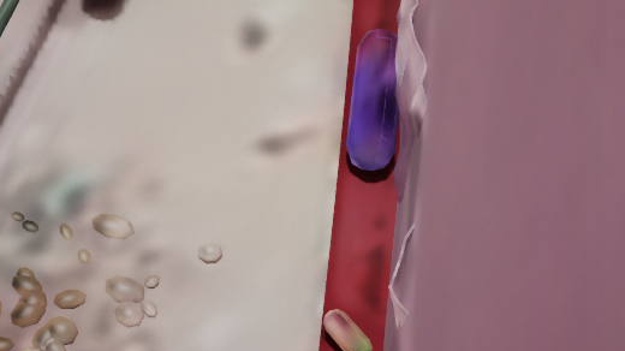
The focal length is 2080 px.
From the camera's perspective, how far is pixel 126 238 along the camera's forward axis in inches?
12.42

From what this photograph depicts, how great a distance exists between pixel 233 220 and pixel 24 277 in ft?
0.110

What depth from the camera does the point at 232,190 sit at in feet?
1.060

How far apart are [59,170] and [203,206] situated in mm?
23

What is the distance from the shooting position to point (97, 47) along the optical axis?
33.4cm

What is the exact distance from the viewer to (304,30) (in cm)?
34.2

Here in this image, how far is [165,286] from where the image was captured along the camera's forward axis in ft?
1.024

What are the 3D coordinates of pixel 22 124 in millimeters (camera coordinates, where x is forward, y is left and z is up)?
(324, 45, 8)

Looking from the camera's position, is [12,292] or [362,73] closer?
[12,292]

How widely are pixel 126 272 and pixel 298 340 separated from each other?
1.09 inches

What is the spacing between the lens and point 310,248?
1.048ft

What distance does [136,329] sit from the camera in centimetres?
30.8

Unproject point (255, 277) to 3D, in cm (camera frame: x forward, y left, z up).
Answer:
(31.5, 0.9, -1.5)

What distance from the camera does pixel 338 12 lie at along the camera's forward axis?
345 millimetres

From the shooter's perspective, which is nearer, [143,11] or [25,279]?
[25,279]

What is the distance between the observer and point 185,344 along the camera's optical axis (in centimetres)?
30.8

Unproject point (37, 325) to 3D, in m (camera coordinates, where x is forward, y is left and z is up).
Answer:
(0.306, 0.040, -0.022)

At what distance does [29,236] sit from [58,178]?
0.037 feet

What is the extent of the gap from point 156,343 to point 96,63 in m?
0.051
